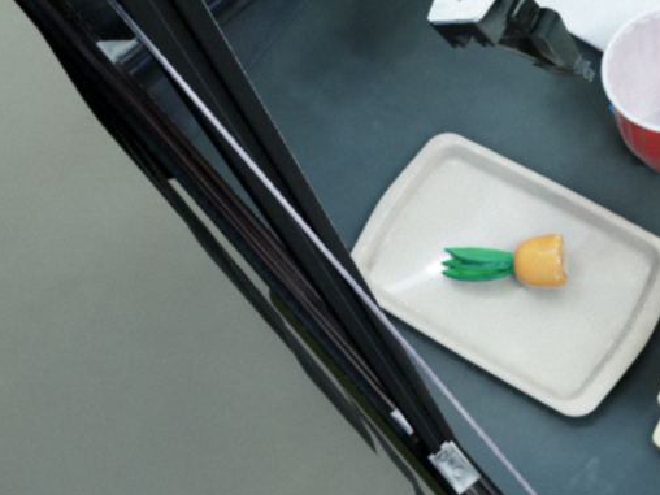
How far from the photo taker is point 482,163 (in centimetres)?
96.9

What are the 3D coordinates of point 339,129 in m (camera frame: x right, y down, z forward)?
(0.008, -0.097, 1.017)

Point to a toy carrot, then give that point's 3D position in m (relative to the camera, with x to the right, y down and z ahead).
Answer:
(534,256), at (0.148, 0.006, 0.899)

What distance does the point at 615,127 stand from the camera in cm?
96.4

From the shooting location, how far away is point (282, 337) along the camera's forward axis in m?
1.46

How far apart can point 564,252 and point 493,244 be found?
0.206ft

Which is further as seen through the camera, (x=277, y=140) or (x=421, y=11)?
(x=421, y=11)

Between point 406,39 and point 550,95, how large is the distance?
5.21 inches

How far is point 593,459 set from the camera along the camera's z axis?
2.878 feet

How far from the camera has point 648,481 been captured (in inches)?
34.00

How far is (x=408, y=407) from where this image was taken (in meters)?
0.74

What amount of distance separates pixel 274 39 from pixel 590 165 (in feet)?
0.96

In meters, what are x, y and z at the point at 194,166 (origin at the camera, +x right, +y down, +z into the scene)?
(-0.112, -0.066, 1.020)

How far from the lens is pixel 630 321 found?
89.9 centimetres

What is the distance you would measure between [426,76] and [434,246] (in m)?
0.15

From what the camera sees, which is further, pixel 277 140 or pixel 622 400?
pixel 622 400

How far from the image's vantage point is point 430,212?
96.9 cm
